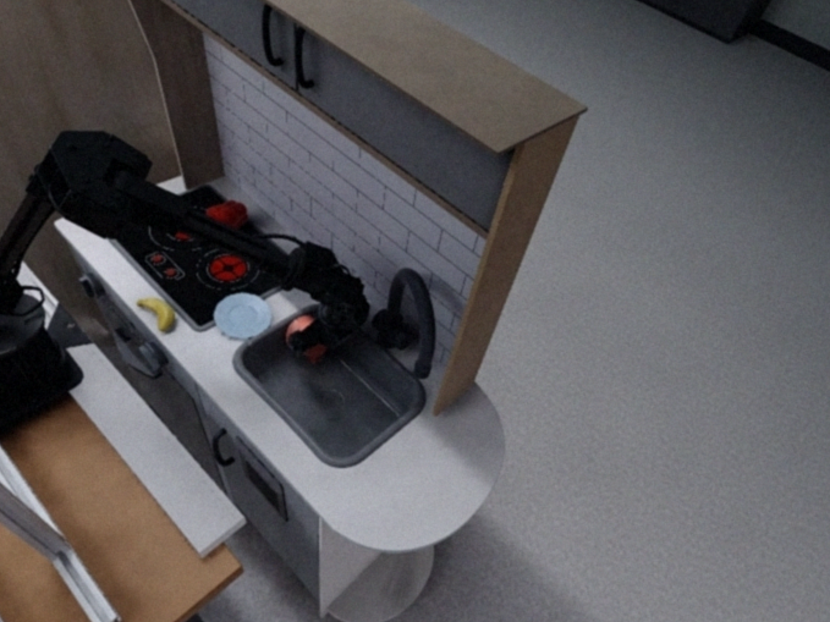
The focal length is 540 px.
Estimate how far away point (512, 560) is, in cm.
119.9
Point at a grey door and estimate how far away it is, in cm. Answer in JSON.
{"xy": [302, 524], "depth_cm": 72.5}
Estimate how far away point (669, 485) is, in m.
1.39
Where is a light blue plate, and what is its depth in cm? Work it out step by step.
Location: (245, 312)
Edges: (214, 315), (272, 315)
Span in the image = 272 - 214 = 58 px
Real span ≈ 7.9 cm
Depth = focal length * real span / span in the image = 540 * 7.9 / 58 = 73.6 cm
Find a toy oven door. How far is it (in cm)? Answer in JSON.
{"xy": [169, 409], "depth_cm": 99.9}
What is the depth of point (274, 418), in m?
0.69
